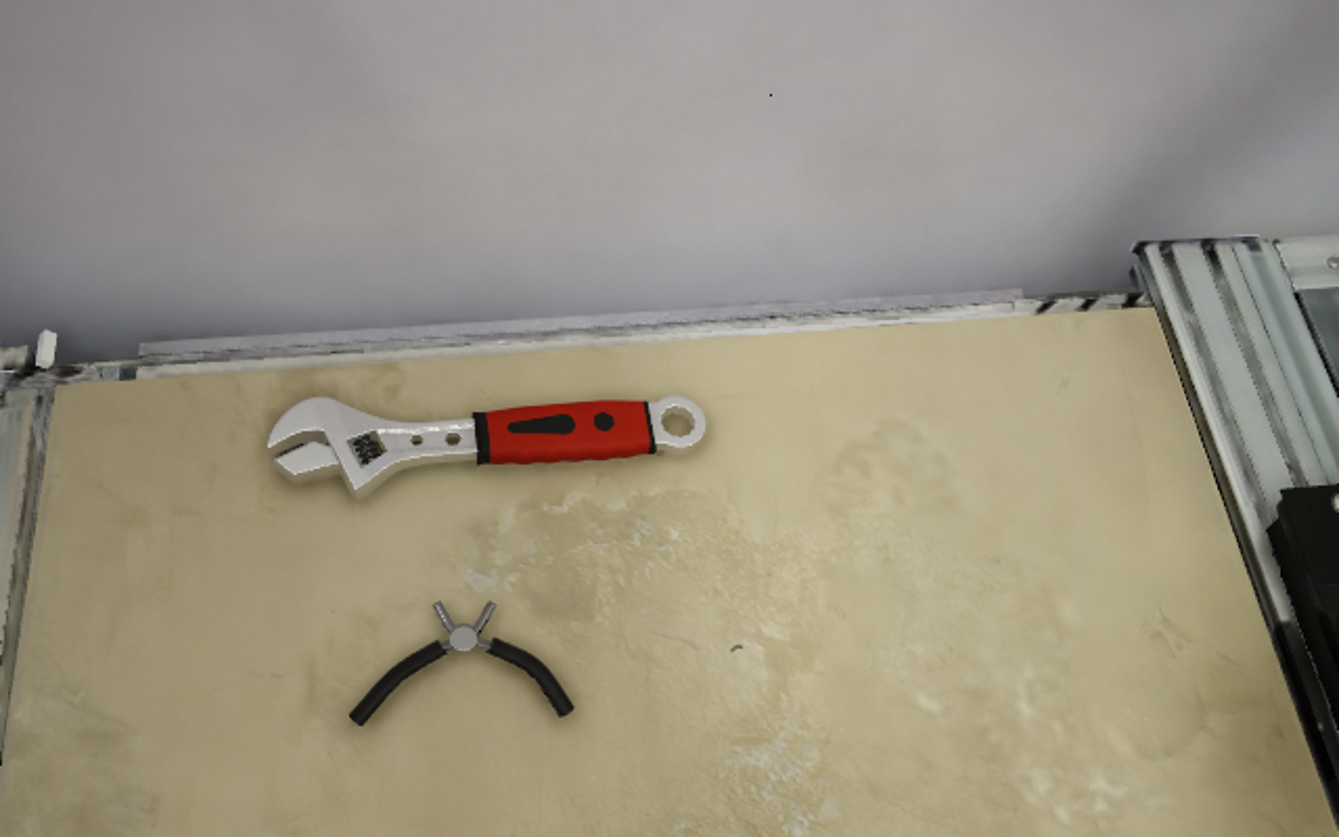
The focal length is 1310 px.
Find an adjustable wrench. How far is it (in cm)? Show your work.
Position in the image: (614, 434)
Opposite edges: (268, 451), (694, 448)
Span in pixels = sqrt((694 - 268)^2 + (451 - 448)^2) = 426 px
Actual span ≈ 25.0 cm
Distance = focal length * actual span / span in pixels = 1310 * 25.0 / 426 = 76.9 cm
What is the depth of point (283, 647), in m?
0.712
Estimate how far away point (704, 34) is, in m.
0.669
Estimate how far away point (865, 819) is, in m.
0.682
